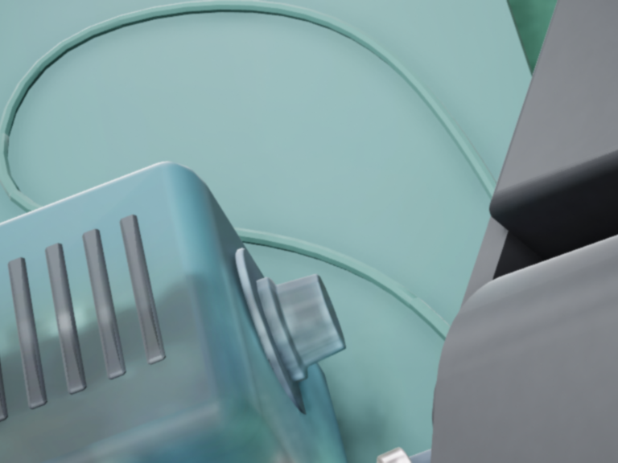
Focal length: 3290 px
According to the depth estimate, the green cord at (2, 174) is 108.7 cm from the camera.
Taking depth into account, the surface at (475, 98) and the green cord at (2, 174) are 16.2 cm apart.
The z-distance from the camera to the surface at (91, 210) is 90.7 cm.
